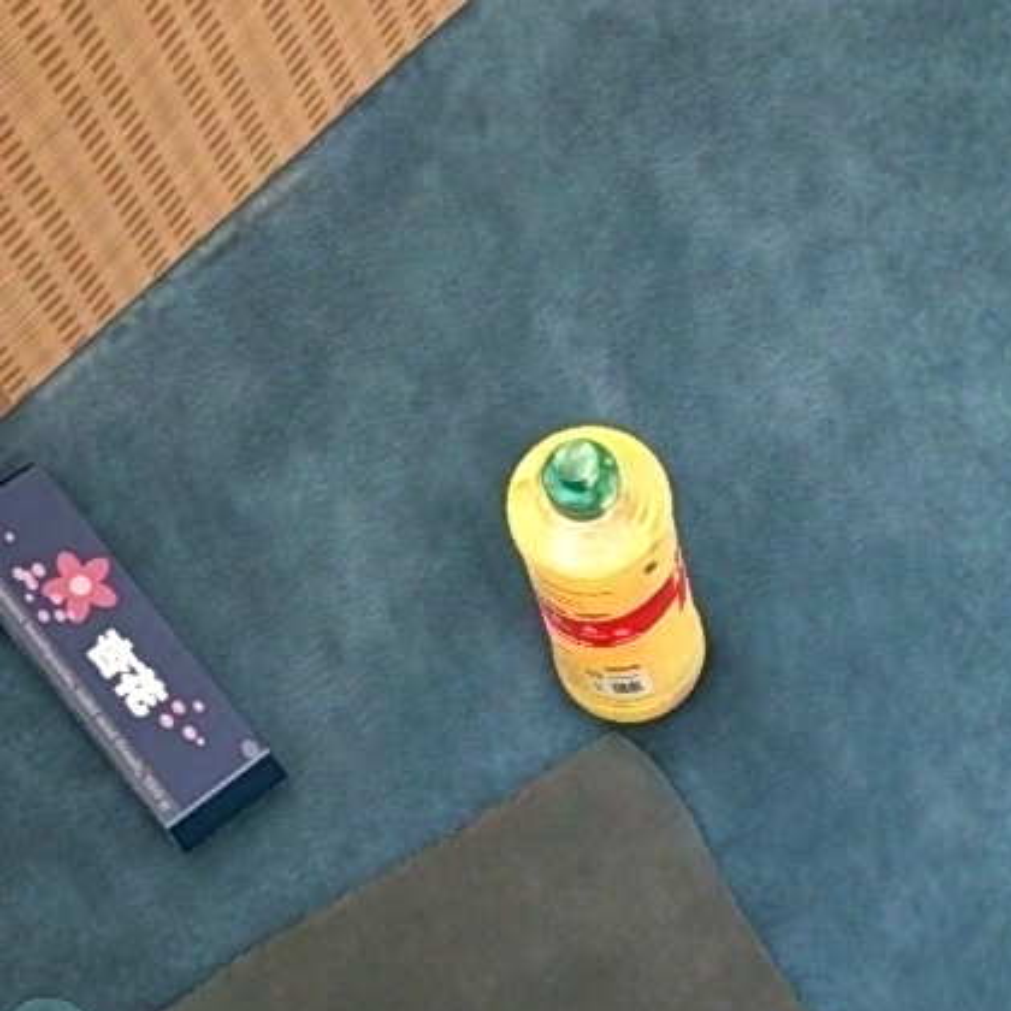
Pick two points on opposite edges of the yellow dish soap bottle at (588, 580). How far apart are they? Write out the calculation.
Real size ≈ 5.8 cm
Edges: (537, 598), (681, 550)
Size in the image = √((681 − 537)² + (598 − 550)²) = 152 px
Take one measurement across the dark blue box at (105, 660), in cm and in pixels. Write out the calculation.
Real size ≈ 5.1 cm
Edges: (60, 696), (161, 616)
Size in the image = √((161 − 60)² + (696 − 616)²) = 129 px
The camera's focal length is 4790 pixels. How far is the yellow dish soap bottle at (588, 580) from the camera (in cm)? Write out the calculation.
Distance = focal length × real size ÷ size in the image = 4790 × 5.8 ÷ 152 = 182.8 cm
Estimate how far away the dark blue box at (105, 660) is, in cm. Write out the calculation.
Distance = focal length × real size ÷ size in the image = 4790 × 5.1 ÷ 129 = 189.4 cm
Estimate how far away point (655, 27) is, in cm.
203.4
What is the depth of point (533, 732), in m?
1.94
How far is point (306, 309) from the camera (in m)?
2.00
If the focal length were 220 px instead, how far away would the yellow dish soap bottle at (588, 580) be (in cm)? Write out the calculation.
Distance = focal length × real size ÷ size in the image = 220 × 5.8 ÷ 152 = 8.4 cm
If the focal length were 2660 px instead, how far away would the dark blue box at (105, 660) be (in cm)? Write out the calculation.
Distance = focal length × real size ÷ size in the image = 2660 × 5.1 ÷ 129 = 105.2 cm
